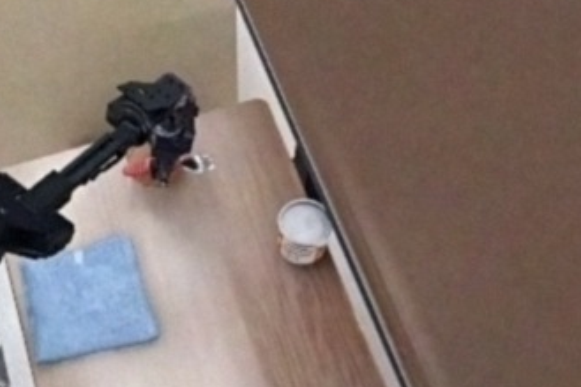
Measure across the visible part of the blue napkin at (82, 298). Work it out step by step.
Actual size: about 14.9 cm
Endpoints: (26, 311), (142, 286)
Size in pixels = sqrt((142 - 26)^2 + (311 - 286)^2) = 119 px
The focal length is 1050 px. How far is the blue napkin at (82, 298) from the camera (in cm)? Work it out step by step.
Distance from the camera = focal length * actual size / size in pixels = 1050 * 14.9 / 119 = 131.5 cm
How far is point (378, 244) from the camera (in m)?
1.224
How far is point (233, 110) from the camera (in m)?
1.458
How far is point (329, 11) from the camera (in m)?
1.405
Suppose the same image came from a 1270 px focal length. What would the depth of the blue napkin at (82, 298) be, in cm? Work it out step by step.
Distance from the camera = focal length * actual size / size in pixels = 1270 * 14.9 / 119 = 159.0 cm
